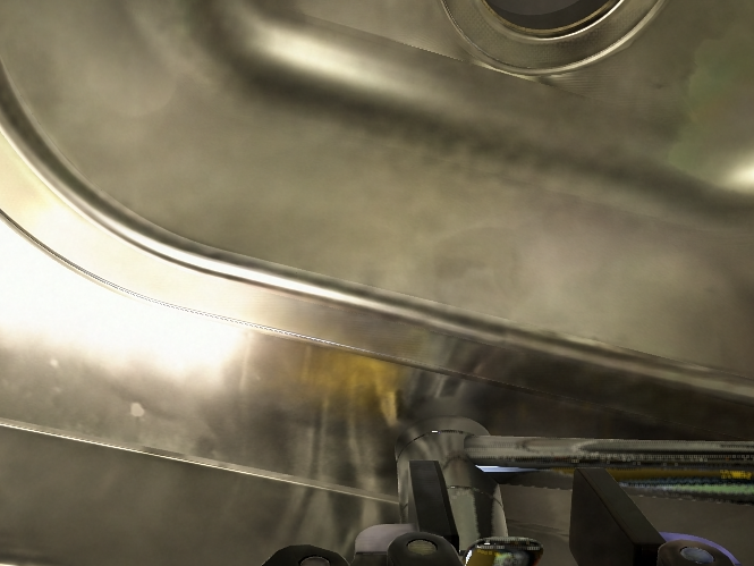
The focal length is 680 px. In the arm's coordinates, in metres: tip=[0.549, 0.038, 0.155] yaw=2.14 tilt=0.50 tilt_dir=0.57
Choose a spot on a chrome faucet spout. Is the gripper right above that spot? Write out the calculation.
Chrome faucet spout: at (703, 470)
Where the gripper would land: (433, 100)
Error right in the image ~ 0.070 m
Error up in the image ~ -0.030 m
Image right, in the arm's axes = (cos(yaw), sin(yaw)) = (cos(2.14), sin(2.14)) = (-0.539, 0.842)
Image up, in the arm's axes = (-sin(yaw), cos(yaw)) = (-0.842, -0.539)
Move = error right * image right + error up * image up = 0.070 * (-0.539, 0.842) + (-0.030) * (-0.842, -0.539) = (-0.012, 0.075) m
Goal = tip + move = (0.549, 0.038) + (-0.012, 0.075) = (0.537, 0.113) m
Length of the move = sqrt((-0.012)**2 + 0.075**2) = 0.076 m
Lined up (within 0.02 m)? 0.076 >= 0.02, so no
